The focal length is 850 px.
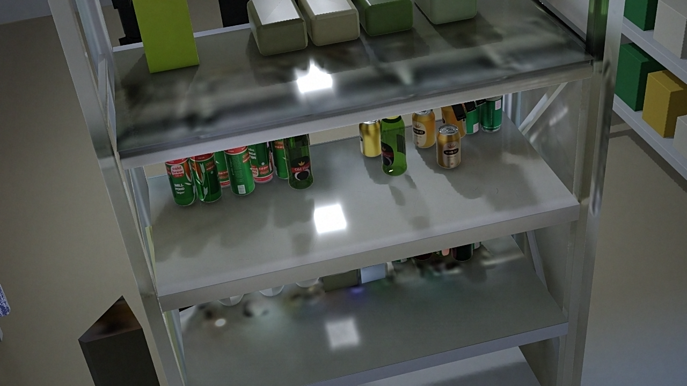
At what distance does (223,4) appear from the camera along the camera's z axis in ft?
8.811

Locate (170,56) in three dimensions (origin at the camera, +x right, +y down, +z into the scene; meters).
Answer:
(-0.422, -0.335, 2.062)

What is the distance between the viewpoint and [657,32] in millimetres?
3774

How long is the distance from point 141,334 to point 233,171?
51.6 centimetres

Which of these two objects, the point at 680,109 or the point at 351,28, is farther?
the point at 680,109

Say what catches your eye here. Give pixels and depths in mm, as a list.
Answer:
- off-white rounded block [270,20]: 2071 mm
- gold can [419,135]: 2435 mm
- green bottle [390,151]: 2306 mm
- tall green red can [182,178]: 2268 mm
- green box [158,26]: 2013 mm
- dark brown box [111,358]: 2338 mm

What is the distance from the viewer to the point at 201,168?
7.405 ft

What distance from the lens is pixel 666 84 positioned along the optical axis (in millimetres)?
3827

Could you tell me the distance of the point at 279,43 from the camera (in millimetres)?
2079

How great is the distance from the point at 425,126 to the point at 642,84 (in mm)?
2042

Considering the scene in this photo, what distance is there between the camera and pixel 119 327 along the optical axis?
231.9 cm

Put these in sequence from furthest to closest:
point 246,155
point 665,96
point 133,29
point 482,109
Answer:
point 665,96 > point 133,29 > point 482,109 > point 246,155

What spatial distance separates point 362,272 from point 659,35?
2.012 m

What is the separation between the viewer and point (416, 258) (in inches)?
106.15

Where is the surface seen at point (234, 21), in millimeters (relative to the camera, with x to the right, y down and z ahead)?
(-352, -554, 2721)

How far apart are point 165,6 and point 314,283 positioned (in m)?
1.029

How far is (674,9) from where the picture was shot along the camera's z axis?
142.26 inches

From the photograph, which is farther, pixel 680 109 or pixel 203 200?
pixel 680 109
